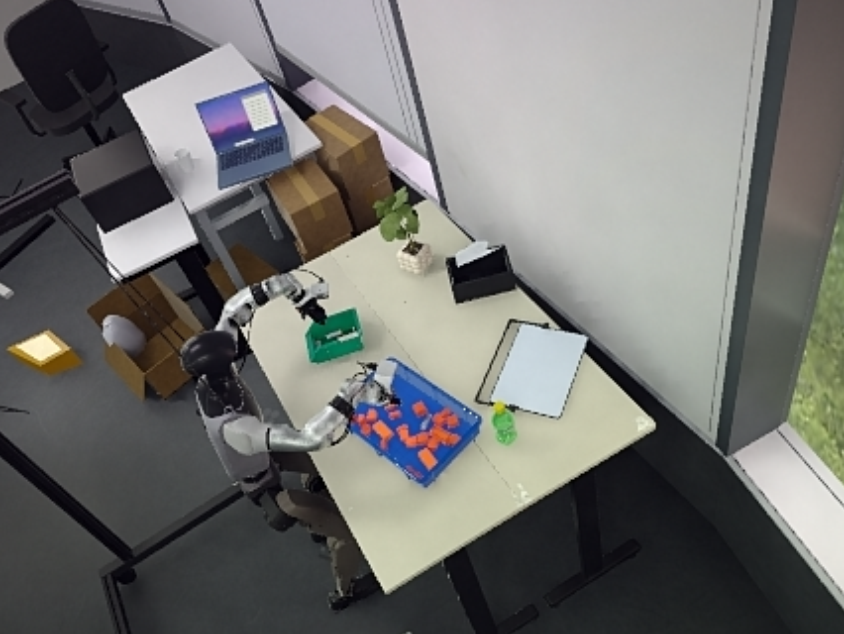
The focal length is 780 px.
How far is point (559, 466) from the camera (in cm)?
199.8
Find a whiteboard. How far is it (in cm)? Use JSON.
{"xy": [555, 361], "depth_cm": 220.6}
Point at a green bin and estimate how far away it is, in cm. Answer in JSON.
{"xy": [314, 331], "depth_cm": 245.7}
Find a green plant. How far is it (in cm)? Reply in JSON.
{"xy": [409, 254], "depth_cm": 252.6}
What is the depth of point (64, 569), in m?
3.079
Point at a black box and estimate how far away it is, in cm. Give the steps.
Position in the image: (466, 288)
Opposite edges: (450, 281), (511, 266)
Span in pixels = √((511 − 450)² + (281 − 266)²) = 63 px
Physical span ≈ 20.8 cm
Distance = focal length × physical span ÷ span in pixels = 780 × 20.8 ÷ 63 = 257.5 cm
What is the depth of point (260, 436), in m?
1.902
